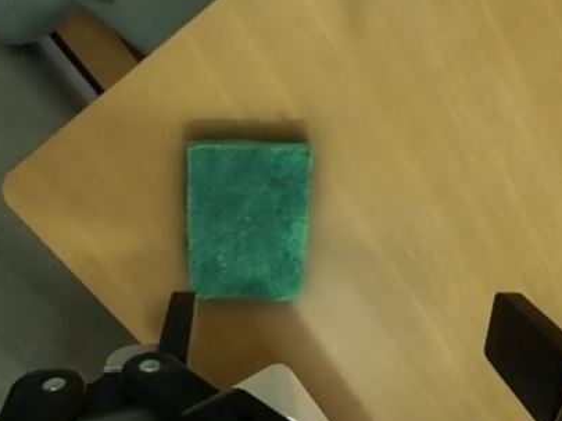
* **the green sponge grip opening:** 2.4 inches
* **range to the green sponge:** 10.7 inches
